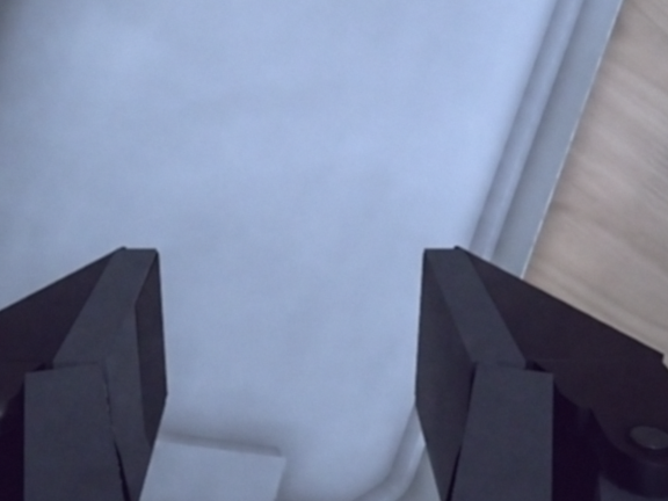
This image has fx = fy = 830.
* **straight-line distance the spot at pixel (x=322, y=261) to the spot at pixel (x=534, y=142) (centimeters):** 8.8
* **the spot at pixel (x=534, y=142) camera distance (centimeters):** 28.7
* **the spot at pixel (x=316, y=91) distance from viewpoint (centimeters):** 24.0
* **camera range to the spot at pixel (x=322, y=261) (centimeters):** 25.5
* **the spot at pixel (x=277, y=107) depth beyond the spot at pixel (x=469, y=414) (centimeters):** 15.1
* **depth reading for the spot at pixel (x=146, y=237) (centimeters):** 21.9
